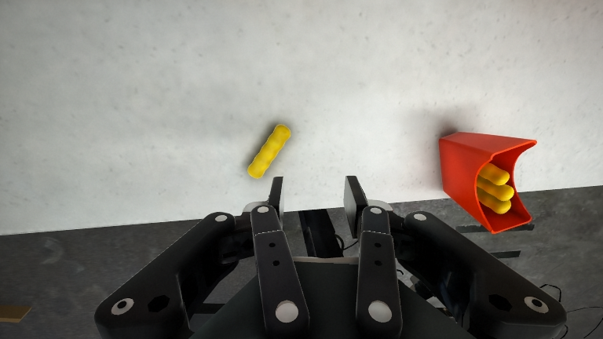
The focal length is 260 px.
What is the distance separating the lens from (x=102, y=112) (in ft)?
0.684

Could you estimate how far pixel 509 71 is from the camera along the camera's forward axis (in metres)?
0.237

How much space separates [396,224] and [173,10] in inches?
8.13

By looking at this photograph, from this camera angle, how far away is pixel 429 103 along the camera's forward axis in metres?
0.239

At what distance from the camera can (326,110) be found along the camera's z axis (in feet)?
0.753

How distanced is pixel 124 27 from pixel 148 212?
6.07 inches

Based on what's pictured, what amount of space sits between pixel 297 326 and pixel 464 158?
0.213m

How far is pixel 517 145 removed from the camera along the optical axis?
0.189m

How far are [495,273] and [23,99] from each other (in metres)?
0.309

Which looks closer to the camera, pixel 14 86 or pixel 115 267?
pixel 14 86

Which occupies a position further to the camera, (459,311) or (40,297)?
(40,297)

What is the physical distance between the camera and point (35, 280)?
124.8 cm

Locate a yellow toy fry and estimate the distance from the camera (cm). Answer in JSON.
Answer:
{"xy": [254, 168], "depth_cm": 23.0}

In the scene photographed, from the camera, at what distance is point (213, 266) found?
0.399ft

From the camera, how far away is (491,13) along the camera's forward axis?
8.49 inches

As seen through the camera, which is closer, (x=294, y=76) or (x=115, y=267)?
(x=294, y=76)

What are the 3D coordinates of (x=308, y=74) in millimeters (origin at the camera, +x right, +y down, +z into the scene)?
(6, -78, 217)

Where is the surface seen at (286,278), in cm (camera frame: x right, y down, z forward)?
(-0.5, 3.4, 8.1)
